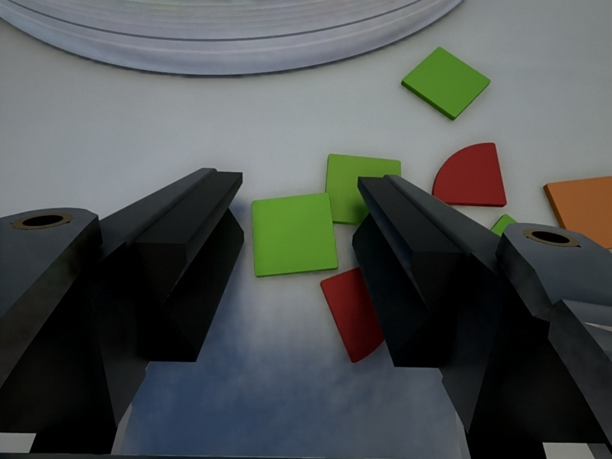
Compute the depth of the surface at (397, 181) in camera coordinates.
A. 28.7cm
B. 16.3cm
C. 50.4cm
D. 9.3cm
D.
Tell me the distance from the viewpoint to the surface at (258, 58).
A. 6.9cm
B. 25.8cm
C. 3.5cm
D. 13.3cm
D.
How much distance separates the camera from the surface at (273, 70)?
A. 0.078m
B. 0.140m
B.
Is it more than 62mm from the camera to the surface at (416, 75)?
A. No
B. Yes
B.
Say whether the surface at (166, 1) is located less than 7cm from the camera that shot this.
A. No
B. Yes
A.
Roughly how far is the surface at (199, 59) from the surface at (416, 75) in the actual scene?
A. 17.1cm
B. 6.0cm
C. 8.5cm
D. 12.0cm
C.
